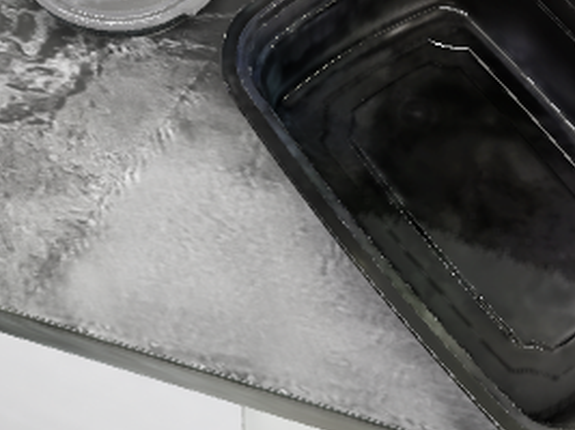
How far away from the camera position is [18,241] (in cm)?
44.0

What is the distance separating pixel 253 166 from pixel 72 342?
0.331 feet

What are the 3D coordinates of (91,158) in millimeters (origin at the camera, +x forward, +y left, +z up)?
(455, 80, 24)

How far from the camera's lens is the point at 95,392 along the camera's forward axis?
0.574 meters

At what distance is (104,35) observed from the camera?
1.542 ft

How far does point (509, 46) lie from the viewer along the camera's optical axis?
1.566 ft

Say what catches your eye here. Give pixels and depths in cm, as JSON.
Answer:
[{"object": "black plastic container", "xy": [410, 104], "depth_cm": 46.7}]

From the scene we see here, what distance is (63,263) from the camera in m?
0.437

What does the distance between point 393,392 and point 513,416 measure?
0.064m

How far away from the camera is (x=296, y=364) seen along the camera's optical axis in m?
0.424

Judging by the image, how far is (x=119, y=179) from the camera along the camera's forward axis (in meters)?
0.452

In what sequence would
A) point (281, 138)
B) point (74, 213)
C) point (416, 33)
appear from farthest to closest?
point (416, 33) → point (74, 213) → point (281, 138)

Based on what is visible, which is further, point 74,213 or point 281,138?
point 74,213

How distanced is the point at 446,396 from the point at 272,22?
0.165 meters

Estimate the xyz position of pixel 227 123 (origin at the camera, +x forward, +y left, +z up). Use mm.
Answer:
(463, 25, 39)

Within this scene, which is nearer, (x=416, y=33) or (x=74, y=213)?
(x=74, y=213)

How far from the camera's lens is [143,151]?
457 millimetres

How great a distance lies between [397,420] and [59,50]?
0.214 meters
